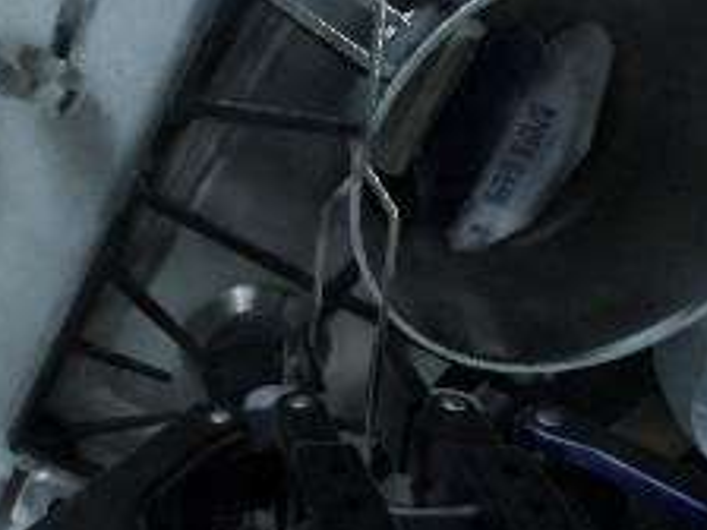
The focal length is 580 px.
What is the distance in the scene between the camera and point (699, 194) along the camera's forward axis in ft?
1.007

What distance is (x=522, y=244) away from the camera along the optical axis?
37.1cm

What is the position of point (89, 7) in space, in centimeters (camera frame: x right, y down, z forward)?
(-15.8, -14.8, 32.2)

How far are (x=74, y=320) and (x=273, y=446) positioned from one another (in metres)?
0.305

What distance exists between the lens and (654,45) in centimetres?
31.8

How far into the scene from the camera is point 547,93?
315mm

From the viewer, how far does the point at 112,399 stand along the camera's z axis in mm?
485

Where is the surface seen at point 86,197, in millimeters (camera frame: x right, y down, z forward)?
(-188, -45, 372)

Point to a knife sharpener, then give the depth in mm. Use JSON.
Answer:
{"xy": [512, 156], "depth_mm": 327}

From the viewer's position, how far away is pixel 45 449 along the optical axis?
16.46 inches

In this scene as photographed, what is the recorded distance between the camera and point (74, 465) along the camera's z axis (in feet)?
1.394

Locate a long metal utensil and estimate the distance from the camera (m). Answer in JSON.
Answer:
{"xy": [58, 99], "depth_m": 0.296}

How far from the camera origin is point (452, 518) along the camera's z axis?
98 mm

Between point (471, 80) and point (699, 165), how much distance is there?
0.108m
